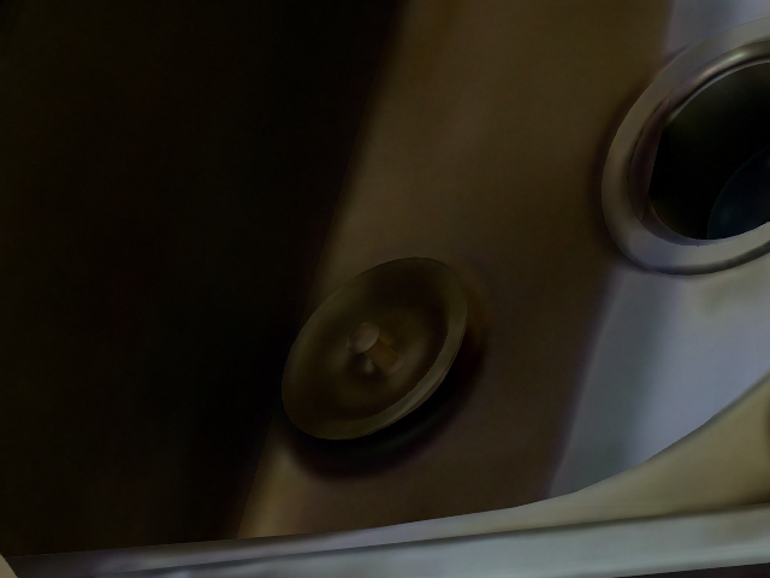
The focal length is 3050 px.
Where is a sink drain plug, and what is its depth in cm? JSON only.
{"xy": [400, 312], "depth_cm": 110.8}
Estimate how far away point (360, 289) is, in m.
1.115
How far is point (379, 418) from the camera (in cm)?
106.5
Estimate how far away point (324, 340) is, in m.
1.114
